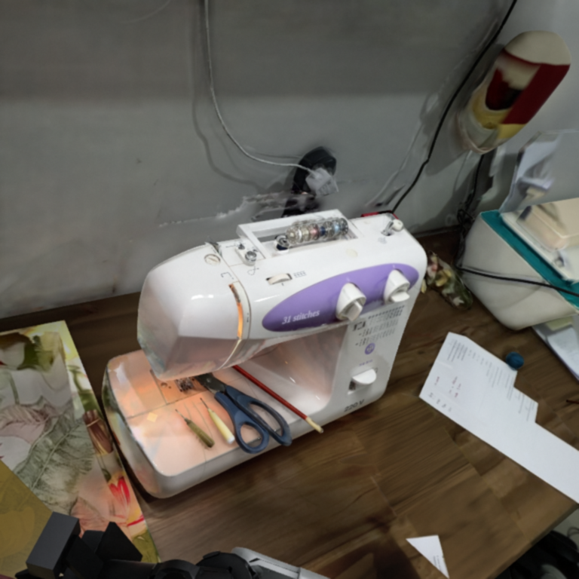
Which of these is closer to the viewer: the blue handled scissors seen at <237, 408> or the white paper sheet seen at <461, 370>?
The blue handled scissors is in front.
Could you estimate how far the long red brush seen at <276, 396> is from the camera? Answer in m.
Roughly 0.697 meters from the viewpoint.
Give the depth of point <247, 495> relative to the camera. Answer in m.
The depth is 0.694 meters.
